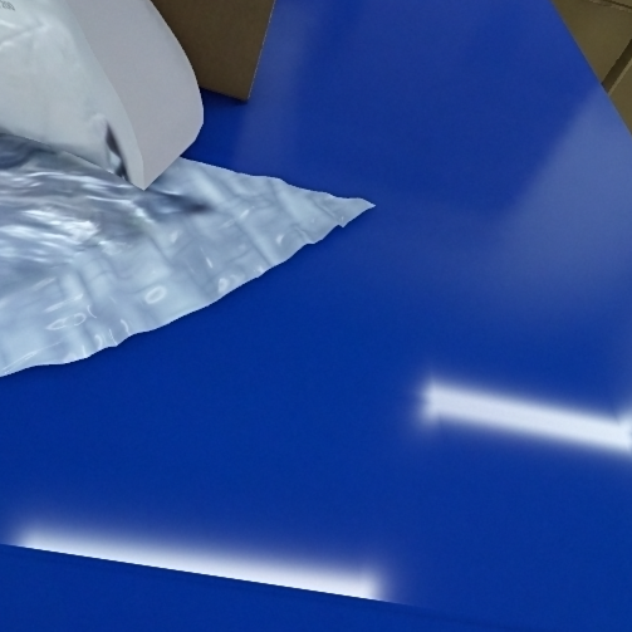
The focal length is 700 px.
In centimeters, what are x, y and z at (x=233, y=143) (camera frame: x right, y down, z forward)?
(-5.9, -11.9, 49.7)

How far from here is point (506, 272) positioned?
0.496 meters

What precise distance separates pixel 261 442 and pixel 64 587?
0.111m

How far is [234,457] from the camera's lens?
0.316 metres

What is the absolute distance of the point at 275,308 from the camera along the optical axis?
0.395 m

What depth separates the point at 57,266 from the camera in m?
0.355

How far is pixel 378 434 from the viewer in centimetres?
35.5

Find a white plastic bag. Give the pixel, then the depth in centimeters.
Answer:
[82,44], 37.5 centimeters

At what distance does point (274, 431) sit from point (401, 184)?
0.263 metres

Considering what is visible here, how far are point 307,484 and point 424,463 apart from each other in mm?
67

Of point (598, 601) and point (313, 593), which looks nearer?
point (313, 593)

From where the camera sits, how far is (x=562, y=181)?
2.027ft

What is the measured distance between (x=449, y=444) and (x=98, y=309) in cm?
19.4

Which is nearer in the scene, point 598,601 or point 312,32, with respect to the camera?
point 598,601

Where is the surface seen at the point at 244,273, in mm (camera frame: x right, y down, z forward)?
(-42, -23, 397)

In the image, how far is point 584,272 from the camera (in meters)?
0.529

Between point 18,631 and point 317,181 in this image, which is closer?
point 18,631

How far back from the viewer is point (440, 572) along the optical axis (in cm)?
31.0
